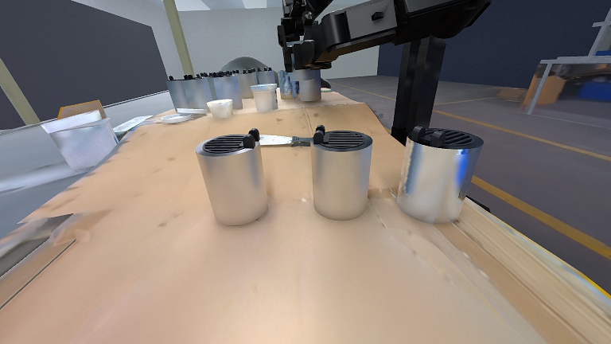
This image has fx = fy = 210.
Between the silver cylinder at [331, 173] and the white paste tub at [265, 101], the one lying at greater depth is the white paste tub.
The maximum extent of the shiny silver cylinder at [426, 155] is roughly 131 mm.
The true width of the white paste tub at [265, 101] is 73 mm.
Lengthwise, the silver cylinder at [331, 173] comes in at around 130 mm.
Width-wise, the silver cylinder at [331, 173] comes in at 78 mm.
